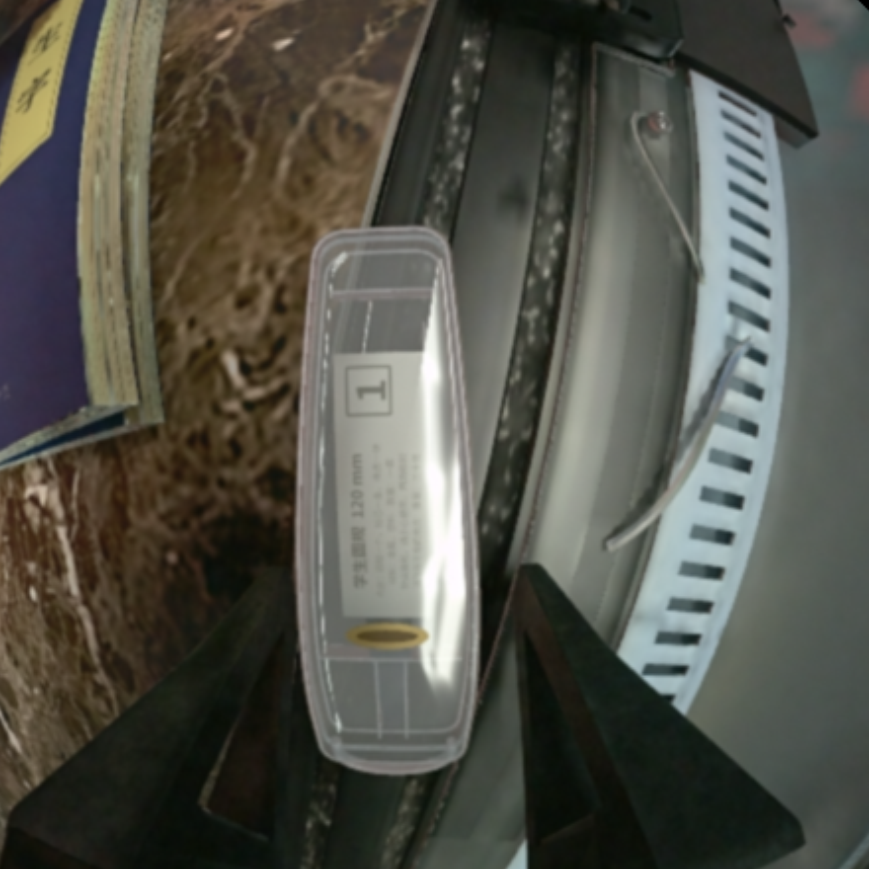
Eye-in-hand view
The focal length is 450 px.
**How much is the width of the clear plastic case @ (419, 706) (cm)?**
3.8

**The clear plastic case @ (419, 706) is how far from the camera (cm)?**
9.9

